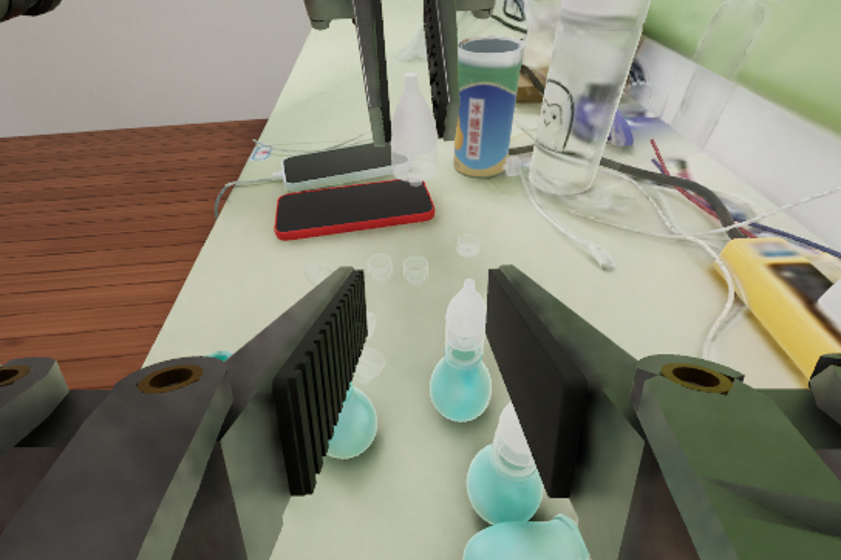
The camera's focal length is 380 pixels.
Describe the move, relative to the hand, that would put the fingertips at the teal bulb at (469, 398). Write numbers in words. Right two centimetres, then down eight centimetres, then forward seven centimetres.
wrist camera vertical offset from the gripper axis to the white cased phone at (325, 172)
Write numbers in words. Up four centimetres.
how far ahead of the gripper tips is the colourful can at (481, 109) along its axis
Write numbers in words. Thirty-two centimetres.
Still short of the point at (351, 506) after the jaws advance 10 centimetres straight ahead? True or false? False.
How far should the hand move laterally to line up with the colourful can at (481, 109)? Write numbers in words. Right six centimetres.
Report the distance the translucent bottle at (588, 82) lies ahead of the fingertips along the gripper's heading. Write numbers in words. Twenty-six centimetres.
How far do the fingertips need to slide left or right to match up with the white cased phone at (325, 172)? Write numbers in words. Left eleven centimetres.
